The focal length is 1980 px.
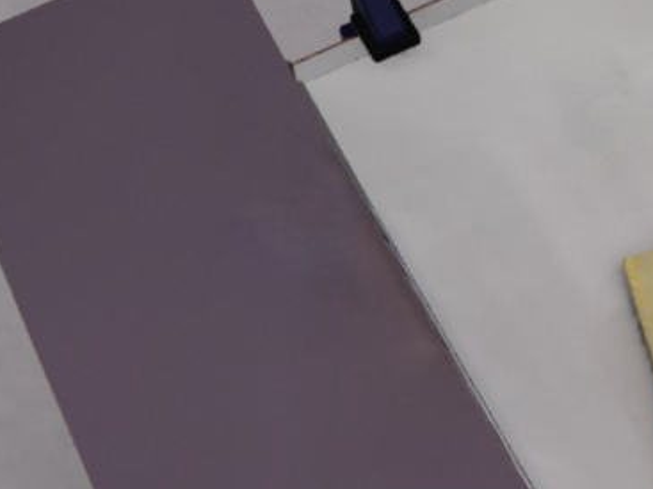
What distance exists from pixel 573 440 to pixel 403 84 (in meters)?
0.220

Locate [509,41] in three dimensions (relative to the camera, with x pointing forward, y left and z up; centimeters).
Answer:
(100.9, -9.3, 10.3)

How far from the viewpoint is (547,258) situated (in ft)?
3.070

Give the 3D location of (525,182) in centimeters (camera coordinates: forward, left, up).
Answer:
(96.1, -9.6, 3.0)

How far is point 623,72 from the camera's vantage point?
0.988 meters

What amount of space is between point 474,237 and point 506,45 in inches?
4.57

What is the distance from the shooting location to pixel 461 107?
0.991m

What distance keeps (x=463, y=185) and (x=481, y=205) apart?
0.015 m

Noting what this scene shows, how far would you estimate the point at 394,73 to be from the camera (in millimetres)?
1009

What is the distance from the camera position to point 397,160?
0.979m

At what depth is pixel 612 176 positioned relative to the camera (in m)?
0.955

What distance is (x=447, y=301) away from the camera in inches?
36.66

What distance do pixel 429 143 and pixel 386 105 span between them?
33mm

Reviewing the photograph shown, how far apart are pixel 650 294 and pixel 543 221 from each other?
2.76 inches

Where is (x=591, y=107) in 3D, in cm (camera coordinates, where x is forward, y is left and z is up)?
(97.9, -13.1, 6.7)

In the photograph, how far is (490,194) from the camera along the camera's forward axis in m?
0.960

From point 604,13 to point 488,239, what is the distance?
5.73 inches

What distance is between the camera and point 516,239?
94.4 cm
